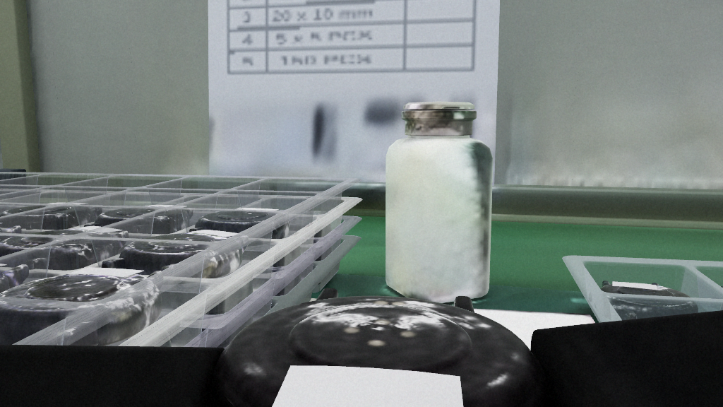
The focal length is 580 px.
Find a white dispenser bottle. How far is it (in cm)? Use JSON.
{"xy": [447, 201], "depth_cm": 29.5}
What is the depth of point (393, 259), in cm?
32.1
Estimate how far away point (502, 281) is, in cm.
36.0
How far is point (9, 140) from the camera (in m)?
0.715
